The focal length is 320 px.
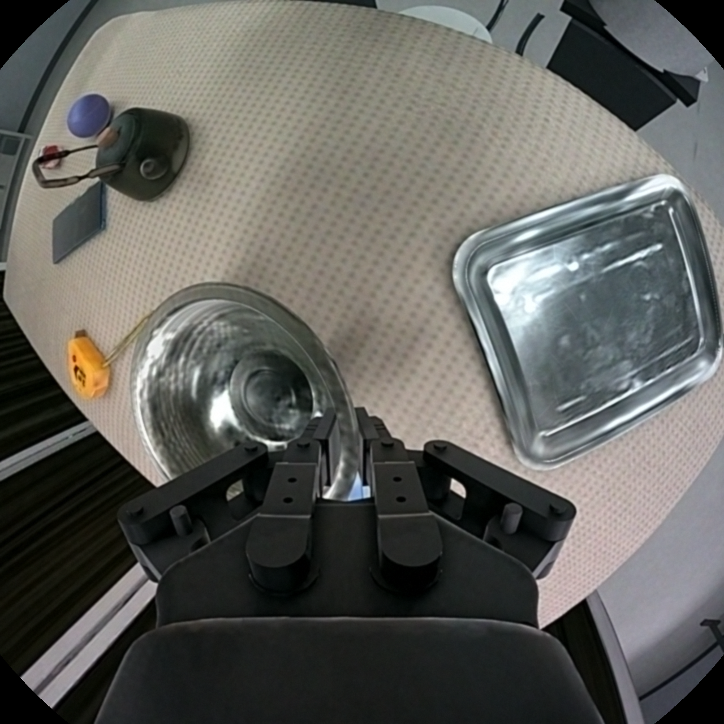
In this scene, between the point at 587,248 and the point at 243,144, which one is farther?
the point at 243,144

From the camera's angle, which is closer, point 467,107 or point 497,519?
point 497,519

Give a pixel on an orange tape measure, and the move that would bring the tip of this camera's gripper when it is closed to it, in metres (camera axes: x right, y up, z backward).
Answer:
(89,357), offset (-0.334, 0.038, -0.149)

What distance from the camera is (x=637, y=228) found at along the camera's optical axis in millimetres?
183

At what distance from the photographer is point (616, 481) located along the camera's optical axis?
233mm

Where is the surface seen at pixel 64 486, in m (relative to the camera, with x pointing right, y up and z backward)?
(-0.709, -0.297, -0.487)

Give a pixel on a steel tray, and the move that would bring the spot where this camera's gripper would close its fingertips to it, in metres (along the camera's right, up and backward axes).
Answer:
[561, 317], offset (0.163, 0.067, -0.065)

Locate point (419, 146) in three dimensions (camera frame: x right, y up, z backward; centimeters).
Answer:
(4.5, 16.9, -20.9)

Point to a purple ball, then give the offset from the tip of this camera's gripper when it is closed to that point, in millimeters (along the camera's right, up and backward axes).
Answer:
[90,119], offset (-333, 337, -63)

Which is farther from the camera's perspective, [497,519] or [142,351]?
[142,351]

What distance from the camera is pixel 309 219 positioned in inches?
9.40

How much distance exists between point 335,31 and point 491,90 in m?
0.161

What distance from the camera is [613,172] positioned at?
0.583ft

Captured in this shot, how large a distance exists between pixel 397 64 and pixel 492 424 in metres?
0.323

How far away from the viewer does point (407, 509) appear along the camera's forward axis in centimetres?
6.9

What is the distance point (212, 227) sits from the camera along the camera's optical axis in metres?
0.255

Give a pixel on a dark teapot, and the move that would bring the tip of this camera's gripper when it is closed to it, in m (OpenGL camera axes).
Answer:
[133, 175], offset (-0.203, 0.205, -0.057)

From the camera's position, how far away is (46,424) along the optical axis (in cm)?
61.3

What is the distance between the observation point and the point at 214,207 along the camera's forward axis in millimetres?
251

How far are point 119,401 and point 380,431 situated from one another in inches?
14.87

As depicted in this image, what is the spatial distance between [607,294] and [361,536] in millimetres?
259
